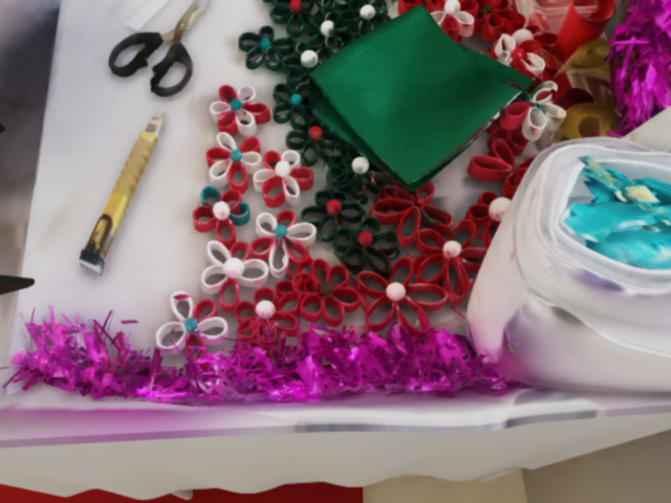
1. From where this photo was taken, how far away is the spot at pixel (284,5) in inches? Round it. Leave out the unit.
23
2. which is nearer, the purple tinsel at (404,353) or the flower at (233,163)
purple tinsel
3. How far do you reckon the flower at (233,163) is from the teal scraps at (619,204) in inches? Round it. Leave out the unit.
11
4. Tell me how far into the scene the folded green felt at (423,83) sits, measured from the camera. (Unit: inches) Round it. Leave out the unit.
20
5. Say the depth of the teal scraps at (619,204). (Unit: inches) Round it. Leave out the unit.
14
6. Checking: how far is the spot at pixel (392,368) from my camera right now in inches? Round it. Leave out the unit.
18
7. how far is the folded green felt at (423,83) from the spot at pixel (231,139) in real life
(Unit: inches) Round it. Leave out the unit.
6
